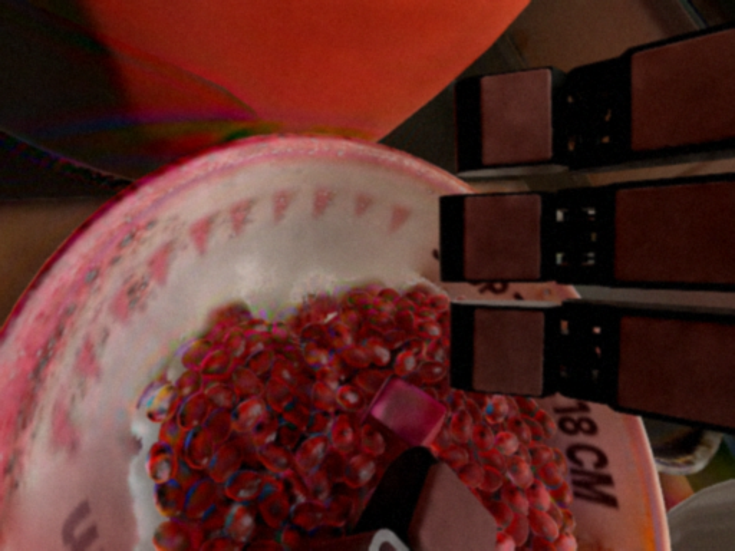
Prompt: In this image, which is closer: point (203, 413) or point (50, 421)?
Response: point (50, 421)

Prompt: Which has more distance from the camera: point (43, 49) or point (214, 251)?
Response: point (214, 251)

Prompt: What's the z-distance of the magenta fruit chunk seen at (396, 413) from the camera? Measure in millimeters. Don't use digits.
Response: one hundred twenty-nine millimetres

